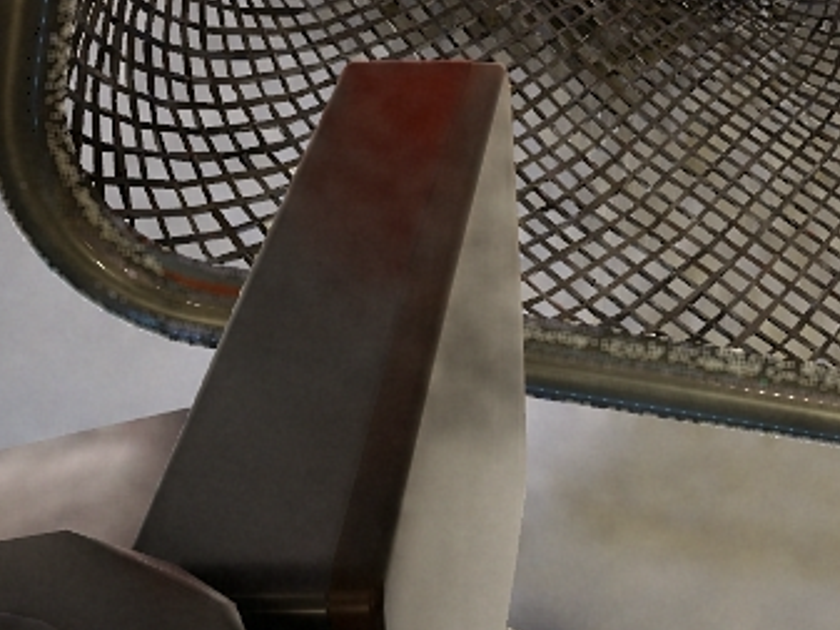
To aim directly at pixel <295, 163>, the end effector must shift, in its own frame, down.
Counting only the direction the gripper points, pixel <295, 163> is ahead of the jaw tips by 8 cm.
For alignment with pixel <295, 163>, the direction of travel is left.
